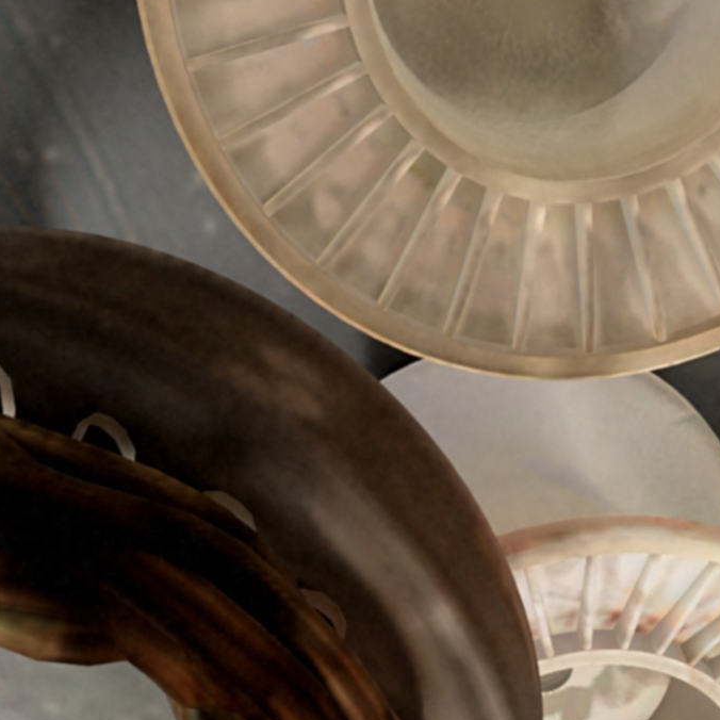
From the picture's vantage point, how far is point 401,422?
0.405ft

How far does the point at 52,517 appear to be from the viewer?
93 millimetres

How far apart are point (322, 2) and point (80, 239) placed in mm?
60

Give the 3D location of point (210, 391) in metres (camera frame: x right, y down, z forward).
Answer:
(-0.015, 0.003, 0.104)

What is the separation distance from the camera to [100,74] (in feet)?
0.81

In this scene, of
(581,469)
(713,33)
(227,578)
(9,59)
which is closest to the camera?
(227,578)

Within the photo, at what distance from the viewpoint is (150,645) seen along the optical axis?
0.10 m

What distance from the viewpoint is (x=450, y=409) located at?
0.27 m

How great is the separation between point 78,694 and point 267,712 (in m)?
0.24

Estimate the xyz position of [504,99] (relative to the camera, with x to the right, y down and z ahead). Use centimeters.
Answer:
(2.8, -5.1, 20.3)

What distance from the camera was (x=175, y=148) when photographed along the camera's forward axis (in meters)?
0.26

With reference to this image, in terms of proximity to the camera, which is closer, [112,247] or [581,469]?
[112,247]

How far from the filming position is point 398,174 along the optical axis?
0.545ft

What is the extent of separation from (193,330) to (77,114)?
160 millimetres

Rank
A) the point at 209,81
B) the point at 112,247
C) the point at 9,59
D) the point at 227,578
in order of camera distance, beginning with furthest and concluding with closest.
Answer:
the point at 9,59 → the point at 209,81 → the point at 112,247 → the point at 227,578

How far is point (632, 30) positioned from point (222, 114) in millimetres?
88

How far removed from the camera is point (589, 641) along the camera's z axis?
20.3cm

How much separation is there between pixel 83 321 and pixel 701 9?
0.14 meters

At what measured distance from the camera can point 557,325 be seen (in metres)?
0.18

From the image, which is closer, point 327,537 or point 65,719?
point 327,537

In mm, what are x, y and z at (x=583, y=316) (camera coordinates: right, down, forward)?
(38, -7, 176)

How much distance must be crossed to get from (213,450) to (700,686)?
144 mm

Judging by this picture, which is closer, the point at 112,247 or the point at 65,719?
the point at 112,247
